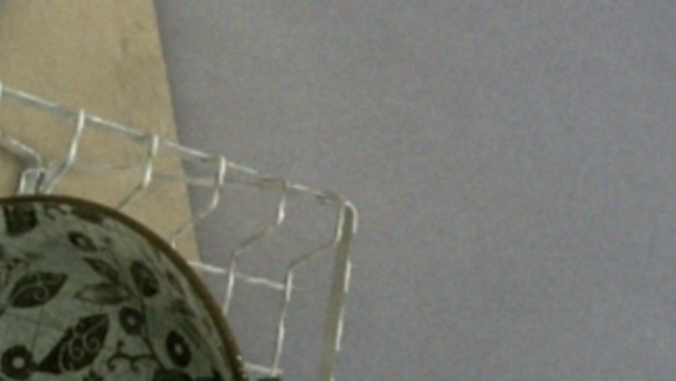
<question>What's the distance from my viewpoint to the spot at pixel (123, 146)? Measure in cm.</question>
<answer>54.5 cm</answer>
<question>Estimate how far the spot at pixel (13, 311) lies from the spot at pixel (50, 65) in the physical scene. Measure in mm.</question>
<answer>318 mm</answer>
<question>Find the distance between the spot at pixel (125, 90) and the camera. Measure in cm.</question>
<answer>54.4 cm</answer>
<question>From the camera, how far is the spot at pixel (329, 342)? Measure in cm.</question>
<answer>40.6 cm</answer>
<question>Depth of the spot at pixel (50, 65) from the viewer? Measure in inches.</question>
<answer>18.0 in</answer>
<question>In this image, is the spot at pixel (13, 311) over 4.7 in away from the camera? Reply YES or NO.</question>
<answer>YES</answer>
